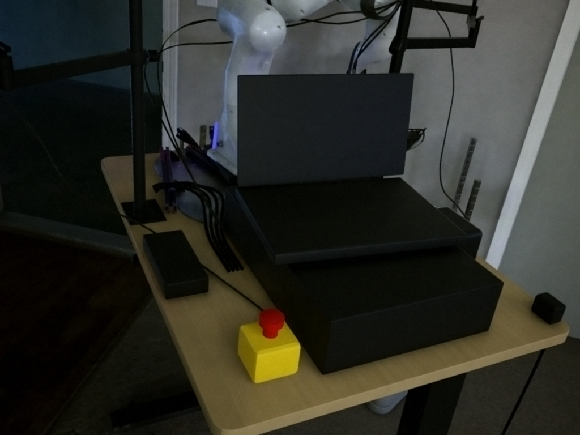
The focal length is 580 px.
Question: How far from the camera would you say the power brick at pixel (171, 251) is? A rough figure will do.
Answer: 43 inches

Question: How far from the camera would you say the dark rail at pixel (167, 165) is? A rough figure will do.
Answer: 57 inches

Question: How far from the camera would you say point (532, 204) is? A rough figure will do.
Answer: 93 inches

